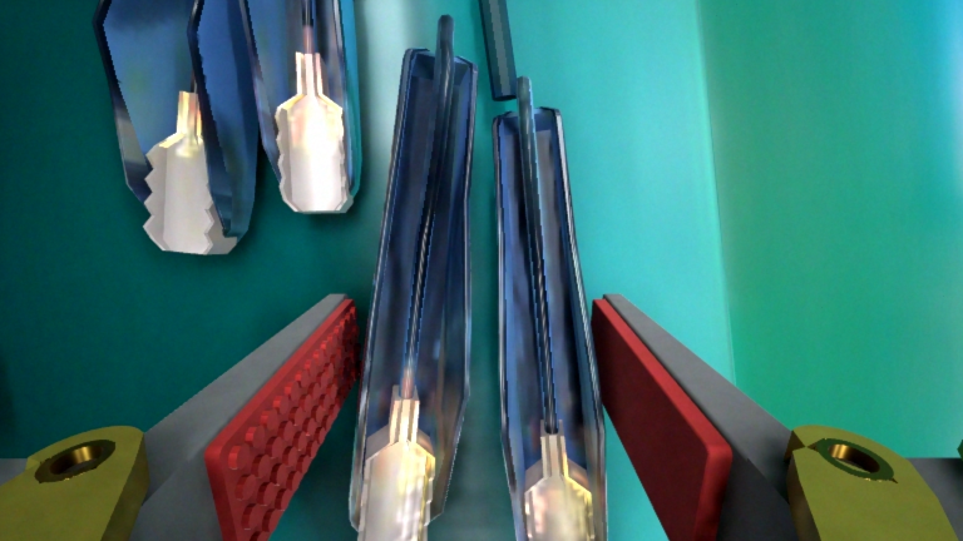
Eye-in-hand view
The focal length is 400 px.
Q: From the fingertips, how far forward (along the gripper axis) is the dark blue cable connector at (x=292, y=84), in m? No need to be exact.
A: 0.03
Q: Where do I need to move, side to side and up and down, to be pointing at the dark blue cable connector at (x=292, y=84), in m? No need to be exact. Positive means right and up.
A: [-0.06, 0.07]
